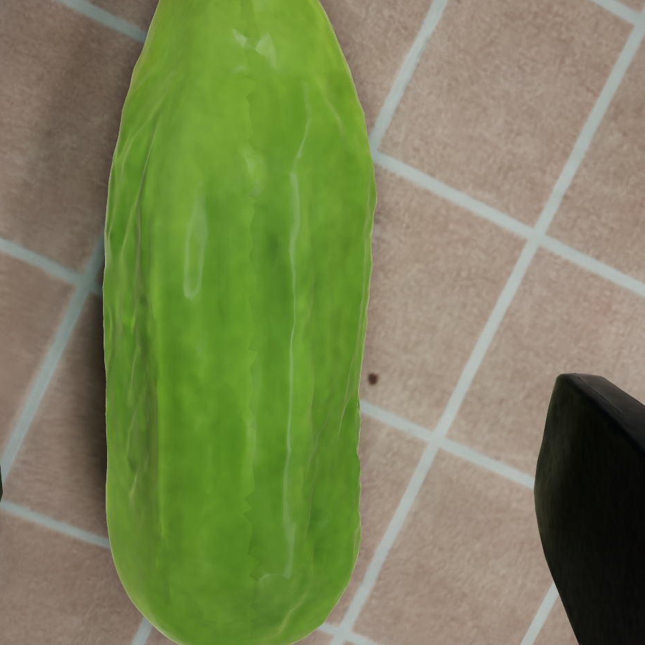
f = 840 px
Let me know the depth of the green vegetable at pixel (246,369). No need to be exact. 0.13 metres.
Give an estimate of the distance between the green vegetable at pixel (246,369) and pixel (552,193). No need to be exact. 0.08 metres.
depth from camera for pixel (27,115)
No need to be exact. 0.16 metres.
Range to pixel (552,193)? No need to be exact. 0.17 metres.
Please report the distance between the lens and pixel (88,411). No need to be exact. 0.17 metres.
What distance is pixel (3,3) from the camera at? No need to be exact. 0.16 metres.
